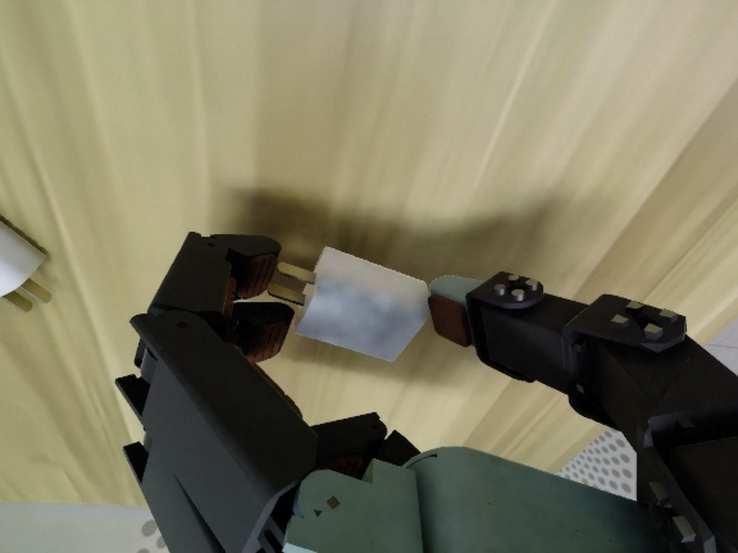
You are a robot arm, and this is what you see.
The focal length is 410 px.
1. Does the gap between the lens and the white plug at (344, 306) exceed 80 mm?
Yes
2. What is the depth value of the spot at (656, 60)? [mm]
143 mm
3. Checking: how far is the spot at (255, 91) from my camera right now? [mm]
143 mm
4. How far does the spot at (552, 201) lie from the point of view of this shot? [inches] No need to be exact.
7 in
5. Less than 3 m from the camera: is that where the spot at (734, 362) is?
Yes
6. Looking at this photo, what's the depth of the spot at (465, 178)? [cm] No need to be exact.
17 cm
